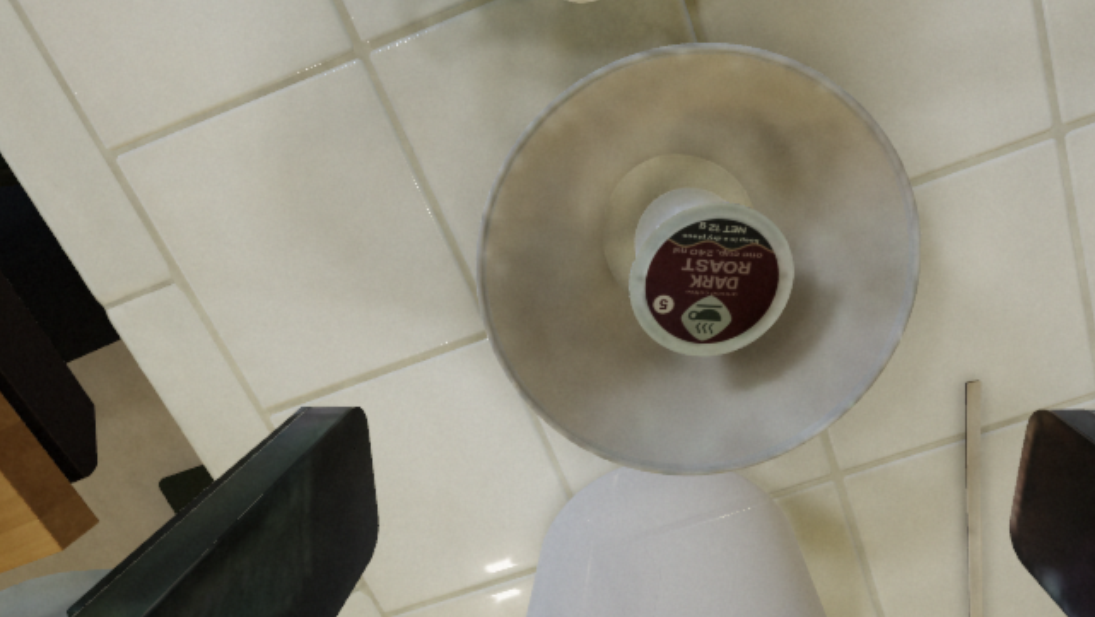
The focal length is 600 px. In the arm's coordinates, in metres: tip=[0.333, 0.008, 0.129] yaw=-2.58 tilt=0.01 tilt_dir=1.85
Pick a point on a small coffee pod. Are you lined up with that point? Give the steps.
Small coffee pod: pixel (696, 299)
Where the gripper would land: (659, 272)
Gap right in the picture ≈ 0.011 m
Gap up in the picture ≈ -0.008 m
Picture right, in the arm's axes = (cos(yaw), sin(yaw)) = (cos(-2.58), sin(-2.58)) = (-0.846, -0.533)
Picture up, in the arm's axes = (-sin(yaw), cos(yaw)) = (0.533, -0.846)
Move = gap right · picture right + gap up · picture up = 0.011 · (-0.846, -0.533) + (-0.008) · (0.533, -0.846) = (-0.014, 0.001) m
Target = tip + move = (0.333, 0.008) + (-0.014, 0.001) = (0.319, 0.009) m
Distance to move = √((-0.014)² + 0.001²) = 0.014 m
Lined up (within 0.02 m)? 0.014 < 0.02, so yes
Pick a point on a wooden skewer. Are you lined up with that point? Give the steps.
Wooden skewer: pixel (974, 568)
Where the gripper would land: (659, 272)
Gap right in the picture ≈ 0.143 m
Gap up in the picture ≈ -0.148 m
Picture right, in the arm's axes = (cos(yaw), sin(yaw)) = (cos(-2.58), sin(-2.58)) = (-0.846, -0.533)
Picture up, in the arm's axes = (-sin(yaw), cos(yaw)) = (0.533, -0.846)
Move = gap right · picture right + gap up · picture up = 0.143 · (-0.846, -0.533) + (-0.148) · (0.533, -0.846) = (-0.200, 0.049) m
Target = tip + move = (0.333, 0.008) + (-0.200, 0.049) = (0.133, 0.057) m
Distance to move = √((-0.200)² + 0.049²) = 0.206 m
Lined up (within 0.02 m)? 0.206 ≥ 0.02, so no
